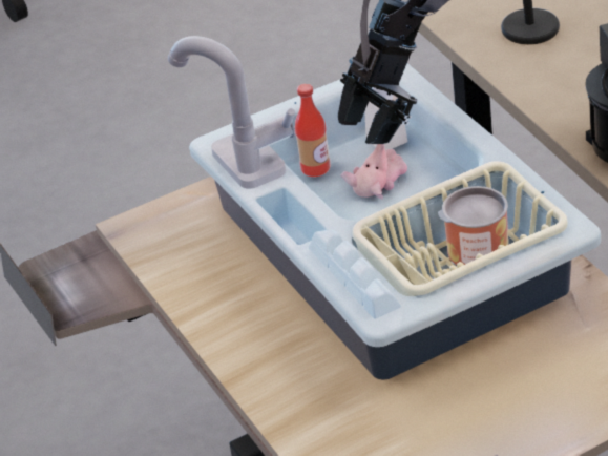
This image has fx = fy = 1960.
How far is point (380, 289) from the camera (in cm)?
185.0
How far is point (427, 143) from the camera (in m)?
2.152
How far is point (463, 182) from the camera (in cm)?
199.0
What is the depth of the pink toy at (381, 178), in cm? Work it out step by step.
Real size ≈ 4.3 cm
Edges: (365, 160), (391, 190)
Size in pixels = √((391 − 365)² + (190 − 160)²) = 40 px
Depth = focal length × real size / size in pixels = 1960 × 4.3 / 40 = 210.7 cm
